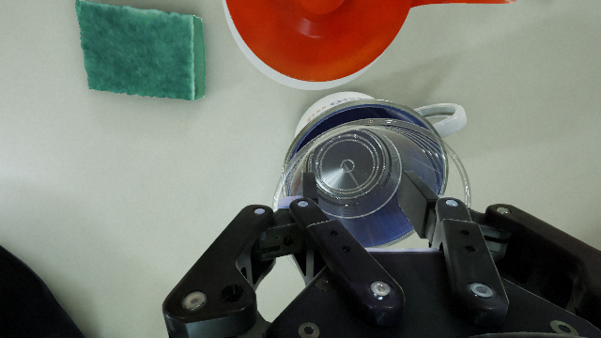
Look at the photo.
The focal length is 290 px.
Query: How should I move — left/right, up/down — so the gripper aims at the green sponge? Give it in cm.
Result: left 15.2; up 6.9
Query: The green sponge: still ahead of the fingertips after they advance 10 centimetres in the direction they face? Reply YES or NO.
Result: NO
